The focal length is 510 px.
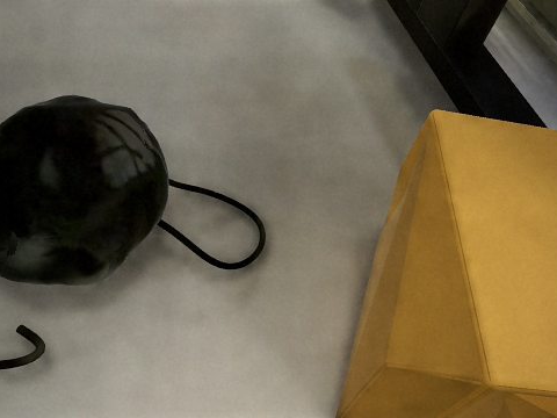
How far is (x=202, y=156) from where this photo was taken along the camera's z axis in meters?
0.508

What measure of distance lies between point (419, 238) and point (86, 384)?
0.249m

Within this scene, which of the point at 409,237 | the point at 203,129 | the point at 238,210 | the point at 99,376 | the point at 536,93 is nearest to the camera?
the point at 409,237

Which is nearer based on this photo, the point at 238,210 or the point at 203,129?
the point at 238,210

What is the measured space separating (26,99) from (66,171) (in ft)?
0.774

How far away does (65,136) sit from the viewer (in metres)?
0.334

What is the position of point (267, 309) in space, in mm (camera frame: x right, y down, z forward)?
(-9, 82, 420)

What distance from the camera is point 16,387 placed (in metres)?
0.350

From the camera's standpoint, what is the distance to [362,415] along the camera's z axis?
1.081 ft

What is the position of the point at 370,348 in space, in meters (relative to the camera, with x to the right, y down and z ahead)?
(0.058, 0.088, 0.322)

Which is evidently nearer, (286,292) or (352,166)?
(286,292)

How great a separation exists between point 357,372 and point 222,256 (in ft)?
0.522

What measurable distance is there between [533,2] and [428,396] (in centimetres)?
69.5

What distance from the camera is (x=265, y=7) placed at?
0.688 m

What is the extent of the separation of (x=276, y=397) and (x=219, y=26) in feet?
1.510

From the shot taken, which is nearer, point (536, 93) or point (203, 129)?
point (203, 129)

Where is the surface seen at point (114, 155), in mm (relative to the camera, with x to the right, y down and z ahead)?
(-110, -36, 343)

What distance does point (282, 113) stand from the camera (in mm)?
567

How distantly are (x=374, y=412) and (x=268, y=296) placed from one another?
0.459 ft

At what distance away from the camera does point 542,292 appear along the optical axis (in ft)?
0.829

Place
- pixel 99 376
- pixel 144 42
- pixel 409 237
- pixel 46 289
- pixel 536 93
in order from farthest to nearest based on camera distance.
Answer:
pixel 536 93 → pixel 144 42 → pixel 46 289 → pixel 99 376 → pixel 409 237

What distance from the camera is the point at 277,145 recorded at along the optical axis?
53.5cm

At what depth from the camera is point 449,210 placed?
280 millimetres
